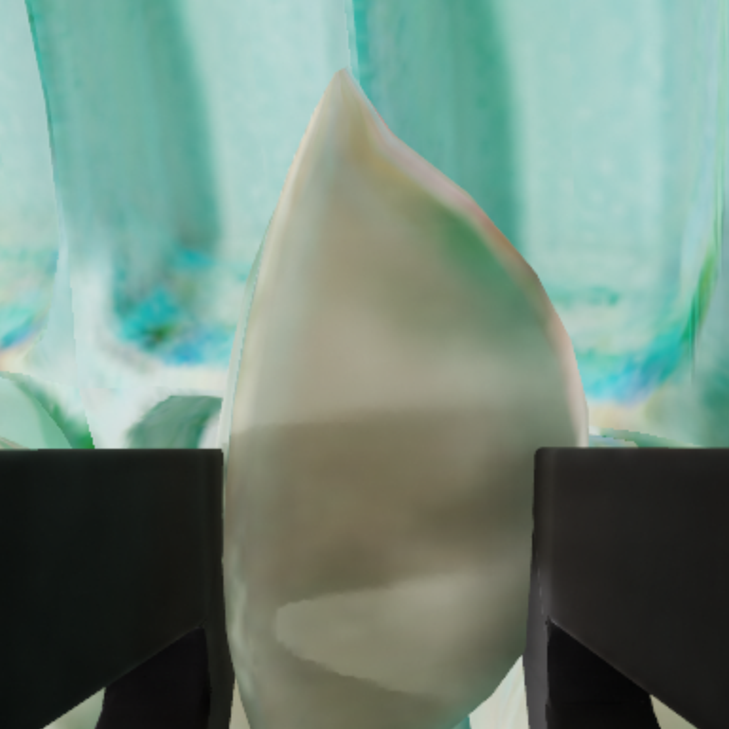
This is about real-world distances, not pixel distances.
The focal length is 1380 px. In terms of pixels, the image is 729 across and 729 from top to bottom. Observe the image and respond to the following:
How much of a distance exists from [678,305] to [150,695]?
0.076 meters

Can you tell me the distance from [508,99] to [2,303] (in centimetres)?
6.7

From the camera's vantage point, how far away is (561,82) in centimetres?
13.7

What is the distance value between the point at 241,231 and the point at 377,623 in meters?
0.078

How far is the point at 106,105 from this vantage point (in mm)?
148

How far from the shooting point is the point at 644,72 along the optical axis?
133 millimetres

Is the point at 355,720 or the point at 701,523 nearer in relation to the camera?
the point at 701,523

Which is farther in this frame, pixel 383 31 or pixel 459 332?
pixel 383 31

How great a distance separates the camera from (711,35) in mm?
125

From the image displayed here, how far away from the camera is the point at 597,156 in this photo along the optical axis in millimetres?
139

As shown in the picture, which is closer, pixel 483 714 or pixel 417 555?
pixel 417 555

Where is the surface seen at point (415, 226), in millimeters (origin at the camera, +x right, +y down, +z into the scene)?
(3, -8, 79)

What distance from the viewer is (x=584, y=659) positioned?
81 mm

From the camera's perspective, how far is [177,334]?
0.154 metres

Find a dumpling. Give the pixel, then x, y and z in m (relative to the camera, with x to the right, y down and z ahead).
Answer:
(362, 275), at (0.000, -0.005, 0.079)

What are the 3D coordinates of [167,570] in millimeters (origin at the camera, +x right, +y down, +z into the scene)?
(-10, 10, 68)

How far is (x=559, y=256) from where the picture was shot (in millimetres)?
144
